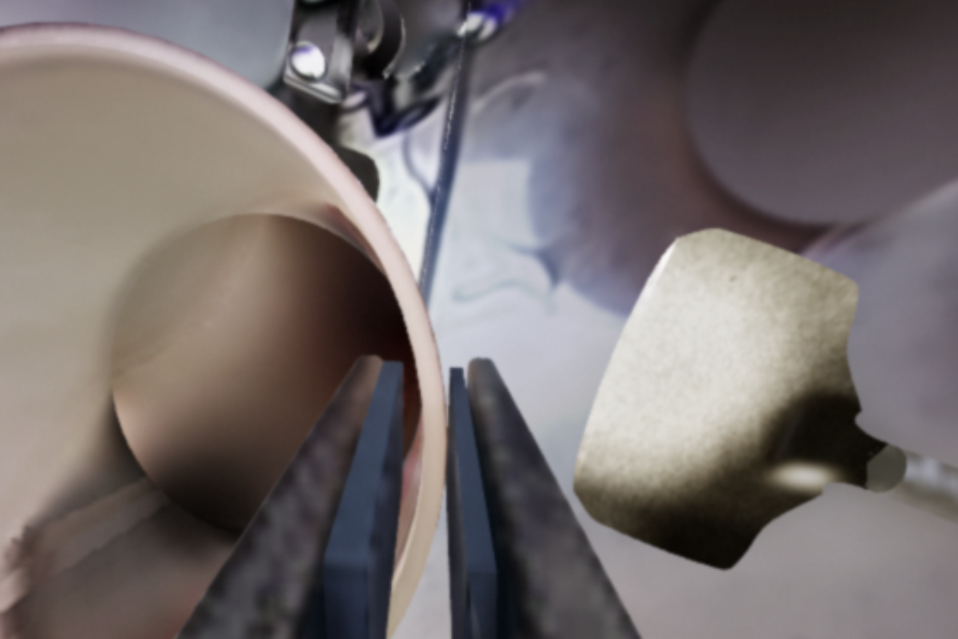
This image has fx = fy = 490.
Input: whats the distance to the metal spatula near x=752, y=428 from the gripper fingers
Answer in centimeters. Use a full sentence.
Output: The gap between the jaw tips and the metal spatula near x=752, y=428 is about 14.8 centimeters.
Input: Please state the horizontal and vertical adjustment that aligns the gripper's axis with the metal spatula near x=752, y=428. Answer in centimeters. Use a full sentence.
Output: To line the gripper up with the metal spatula near x=752, y=428 in its own frame, it should move 11.4 centimeters right and 4.4 centimeters down.
